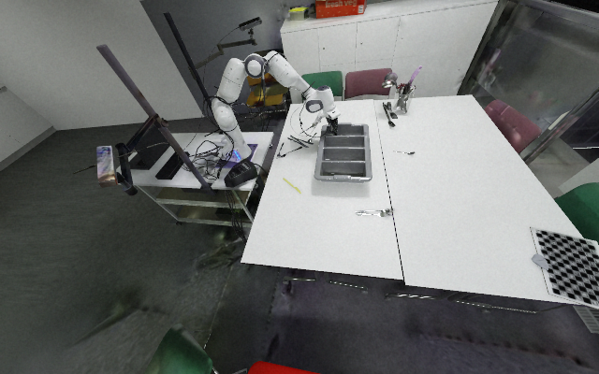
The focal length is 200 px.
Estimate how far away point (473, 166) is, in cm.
115.2
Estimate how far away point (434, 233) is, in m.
0.942
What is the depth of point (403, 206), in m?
1.054
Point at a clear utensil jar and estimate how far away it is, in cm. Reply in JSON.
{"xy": [404, 100], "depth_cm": 146.7}
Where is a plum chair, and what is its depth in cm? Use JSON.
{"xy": [370, 85], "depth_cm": 214.5}
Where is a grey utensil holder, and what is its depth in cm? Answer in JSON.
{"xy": [342, 162], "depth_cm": 118.2}
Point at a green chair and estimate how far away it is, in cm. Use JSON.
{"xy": [175, 354], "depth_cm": 99.6}
